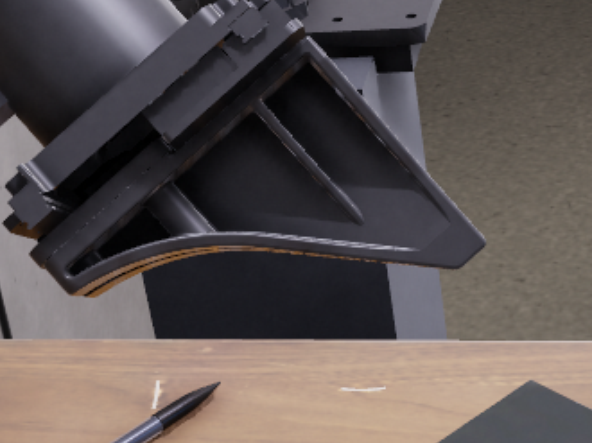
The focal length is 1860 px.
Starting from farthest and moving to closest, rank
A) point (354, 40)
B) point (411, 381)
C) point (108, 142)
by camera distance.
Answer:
point (354, 40), point (411, 381), point (108, 142)

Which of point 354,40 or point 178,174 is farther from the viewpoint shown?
point 354,40

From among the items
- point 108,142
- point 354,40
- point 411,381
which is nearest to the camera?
point 108,142

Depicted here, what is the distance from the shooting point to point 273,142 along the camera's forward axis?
1.782ft

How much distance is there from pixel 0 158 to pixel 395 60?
959 millimetres

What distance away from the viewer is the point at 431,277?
1.143 metres

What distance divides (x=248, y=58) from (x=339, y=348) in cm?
25.1

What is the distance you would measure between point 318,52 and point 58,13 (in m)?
0.075

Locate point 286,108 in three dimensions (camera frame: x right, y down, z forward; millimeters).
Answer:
(-3, -33, 543)

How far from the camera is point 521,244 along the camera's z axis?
2475mm

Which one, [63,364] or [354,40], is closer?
[63,364]

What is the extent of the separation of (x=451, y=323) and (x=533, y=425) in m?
1.788

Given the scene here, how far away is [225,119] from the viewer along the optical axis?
52.6 centimetres

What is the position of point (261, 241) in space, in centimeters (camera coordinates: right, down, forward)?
(-1.0, 0.6, 53.5)

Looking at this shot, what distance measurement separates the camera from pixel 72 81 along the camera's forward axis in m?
0.527

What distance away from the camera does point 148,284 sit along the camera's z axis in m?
1.045

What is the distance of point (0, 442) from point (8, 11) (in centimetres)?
24.6

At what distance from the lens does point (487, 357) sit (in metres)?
0.727

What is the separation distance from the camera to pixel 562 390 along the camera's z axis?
27.64 inches

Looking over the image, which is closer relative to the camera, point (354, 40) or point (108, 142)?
point (108, 142)

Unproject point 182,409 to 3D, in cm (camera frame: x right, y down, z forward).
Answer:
(-4.4, 7.2, 71.6)

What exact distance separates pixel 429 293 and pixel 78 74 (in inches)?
24.86

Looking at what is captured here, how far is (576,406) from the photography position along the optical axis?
0.559m
